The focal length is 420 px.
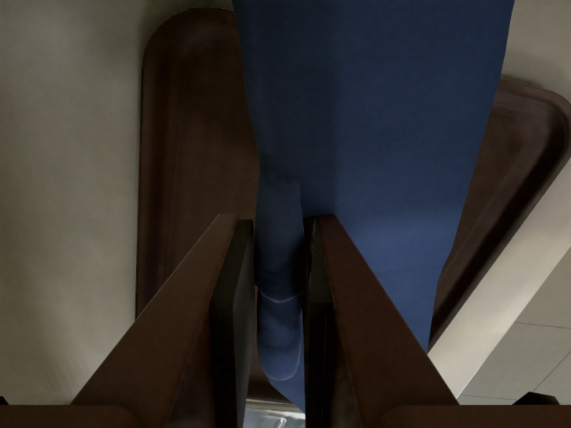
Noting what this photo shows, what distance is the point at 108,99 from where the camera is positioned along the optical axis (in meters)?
0.296

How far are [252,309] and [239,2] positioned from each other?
5.5 centimetres

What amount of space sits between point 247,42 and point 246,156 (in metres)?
0.257

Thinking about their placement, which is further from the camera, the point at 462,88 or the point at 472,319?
the point at 472,319

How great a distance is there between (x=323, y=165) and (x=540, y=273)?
407 mm

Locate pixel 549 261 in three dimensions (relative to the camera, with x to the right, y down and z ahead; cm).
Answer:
(24.9, 4.5, 39.3)

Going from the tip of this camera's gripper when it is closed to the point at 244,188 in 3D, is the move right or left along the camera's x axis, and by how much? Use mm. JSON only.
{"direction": "left", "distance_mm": 32}

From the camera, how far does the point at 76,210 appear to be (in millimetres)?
355

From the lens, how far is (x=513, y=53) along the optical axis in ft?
0.913

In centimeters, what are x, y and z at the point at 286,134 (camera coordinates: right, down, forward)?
(0.0, -1.4, 7.4)

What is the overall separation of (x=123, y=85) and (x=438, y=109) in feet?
0.870

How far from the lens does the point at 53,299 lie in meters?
0.421

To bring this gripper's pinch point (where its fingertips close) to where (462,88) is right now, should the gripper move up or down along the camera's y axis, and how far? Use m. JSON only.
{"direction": "up", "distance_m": 0.036}

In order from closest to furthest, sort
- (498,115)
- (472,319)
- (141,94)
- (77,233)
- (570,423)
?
1. (570,423)
2. (141,94)
3. (498,115)
4. (77,233)
5. (472,319)

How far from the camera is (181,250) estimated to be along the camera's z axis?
0.377 meters

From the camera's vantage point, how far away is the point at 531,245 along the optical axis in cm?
38.0

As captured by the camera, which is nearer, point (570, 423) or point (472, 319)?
point (570, 423)

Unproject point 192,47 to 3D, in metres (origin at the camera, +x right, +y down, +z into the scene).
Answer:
(-0.060, -0.108, 0.270)

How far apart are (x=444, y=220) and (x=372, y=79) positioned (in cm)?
4.1

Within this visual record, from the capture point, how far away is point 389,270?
0.336ft

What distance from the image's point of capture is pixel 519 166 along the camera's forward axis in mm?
324

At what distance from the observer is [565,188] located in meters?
0.343

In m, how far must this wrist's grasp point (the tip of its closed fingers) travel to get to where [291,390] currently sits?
0.044

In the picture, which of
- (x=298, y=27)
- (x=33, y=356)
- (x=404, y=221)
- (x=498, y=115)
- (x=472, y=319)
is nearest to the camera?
(x=298, y=27)

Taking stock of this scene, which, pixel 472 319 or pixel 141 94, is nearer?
pixel 141 94

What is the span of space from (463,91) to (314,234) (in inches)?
1.49

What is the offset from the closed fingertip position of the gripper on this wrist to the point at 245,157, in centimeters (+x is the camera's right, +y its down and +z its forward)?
(-2.9, -5.6, 23.1)
